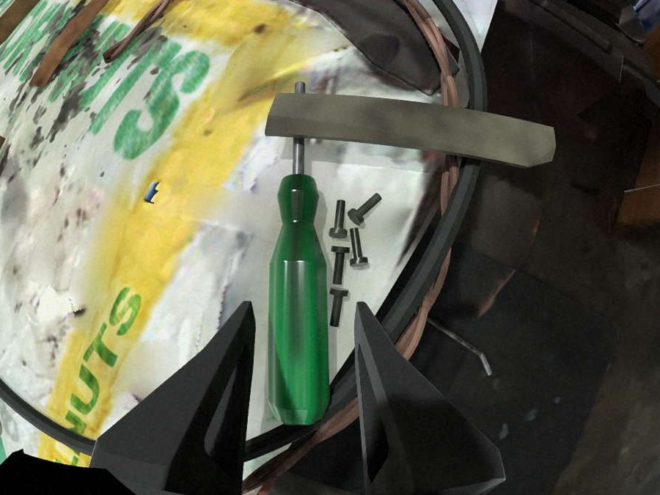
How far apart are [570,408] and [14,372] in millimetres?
756

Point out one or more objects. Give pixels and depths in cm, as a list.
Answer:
- green handled screwdriver (306, 389): 12.0 cm
- black cable (391, 323): 13.8 cm
- grey flat file (369, 122): 13.4 cm
- flat reddish-brown strip (66, 37): 15.2 cm

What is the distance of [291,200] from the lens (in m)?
0.13

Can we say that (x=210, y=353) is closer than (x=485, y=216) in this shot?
Yes

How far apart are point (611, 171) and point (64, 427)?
89.1cm

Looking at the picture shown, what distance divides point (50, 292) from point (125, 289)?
0.05m

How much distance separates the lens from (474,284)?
50.1cm

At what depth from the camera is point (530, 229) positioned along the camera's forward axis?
20.50 inches

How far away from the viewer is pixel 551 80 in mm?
287

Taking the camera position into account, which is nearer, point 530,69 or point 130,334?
point 130,334

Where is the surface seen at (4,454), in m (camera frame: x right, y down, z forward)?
(-0.219, 0.138, 0.125)

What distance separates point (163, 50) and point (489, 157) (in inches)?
7.17

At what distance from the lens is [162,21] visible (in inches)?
6.46

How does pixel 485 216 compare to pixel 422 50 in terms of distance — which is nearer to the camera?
pixel 422 50

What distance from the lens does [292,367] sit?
0.12 m

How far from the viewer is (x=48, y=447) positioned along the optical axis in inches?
5.07

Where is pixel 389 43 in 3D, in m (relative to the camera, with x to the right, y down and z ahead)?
(0.032, -0.106, 0.155)

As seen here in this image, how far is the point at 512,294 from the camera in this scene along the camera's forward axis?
0.50 metres
